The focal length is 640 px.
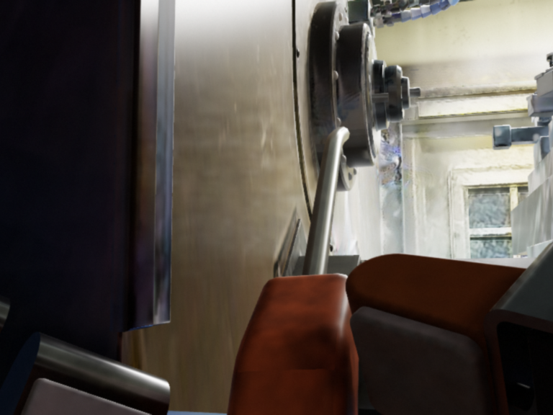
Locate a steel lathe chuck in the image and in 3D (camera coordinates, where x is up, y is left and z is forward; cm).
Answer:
(361, 108), at (9.3, -8.0, 60.0)

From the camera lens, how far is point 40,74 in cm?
15.8

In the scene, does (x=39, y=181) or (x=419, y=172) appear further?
(x=419, y=172)

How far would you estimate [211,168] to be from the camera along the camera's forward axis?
1.084 ft

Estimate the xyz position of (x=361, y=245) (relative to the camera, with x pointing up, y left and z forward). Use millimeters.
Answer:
(-57, -129, 960)

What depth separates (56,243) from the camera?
0.152 m

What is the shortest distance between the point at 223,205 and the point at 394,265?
0.237 meters

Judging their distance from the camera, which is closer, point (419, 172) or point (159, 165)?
point (159, 165)

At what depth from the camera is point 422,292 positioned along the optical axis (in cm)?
10.6

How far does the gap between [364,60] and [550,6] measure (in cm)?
80.0

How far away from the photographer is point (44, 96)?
0.157 metres

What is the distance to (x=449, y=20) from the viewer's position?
1.276 metres

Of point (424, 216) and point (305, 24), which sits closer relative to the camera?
point (305, 24)

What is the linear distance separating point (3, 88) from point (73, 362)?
3.04 inches

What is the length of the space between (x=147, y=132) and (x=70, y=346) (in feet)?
0.185

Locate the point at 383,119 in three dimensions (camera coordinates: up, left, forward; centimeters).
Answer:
(8.9, -10.8, 64.3)

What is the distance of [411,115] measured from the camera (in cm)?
127.6

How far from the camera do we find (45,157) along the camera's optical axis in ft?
0.508
